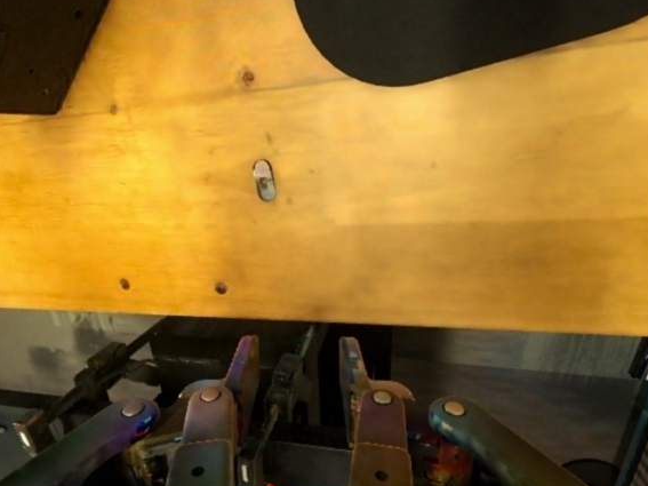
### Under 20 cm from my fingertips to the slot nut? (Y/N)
Y

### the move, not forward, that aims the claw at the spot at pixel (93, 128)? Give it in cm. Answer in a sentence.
Depth aside, aligning with the spot at pixel (93, 128) needs a move of 13.4 cm to the left and 9.8 cm up.

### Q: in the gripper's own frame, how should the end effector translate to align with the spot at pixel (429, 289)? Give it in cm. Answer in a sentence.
The planar move that aligns the end effector with the spot at pixel (429, 289) is 7.6 cm to the right and 0.5 cm up.

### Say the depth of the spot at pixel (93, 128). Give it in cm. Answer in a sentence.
Seen from the camera, the spot at pixel (93, 128) lies at a depth of 22.6 cm.

